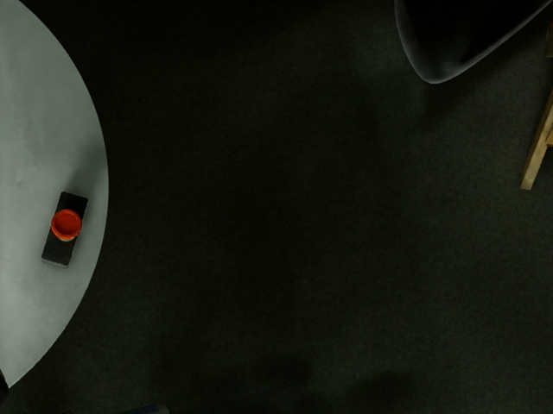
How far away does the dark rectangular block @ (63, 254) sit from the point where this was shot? 2.72 m
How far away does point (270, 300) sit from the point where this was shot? 3.89 m
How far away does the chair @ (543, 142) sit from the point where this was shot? 3.94 m
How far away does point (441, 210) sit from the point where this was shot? 4.01 m
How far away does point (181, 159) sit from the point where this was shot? 3.95 m
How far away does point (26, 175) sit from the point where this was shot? 2.78 m
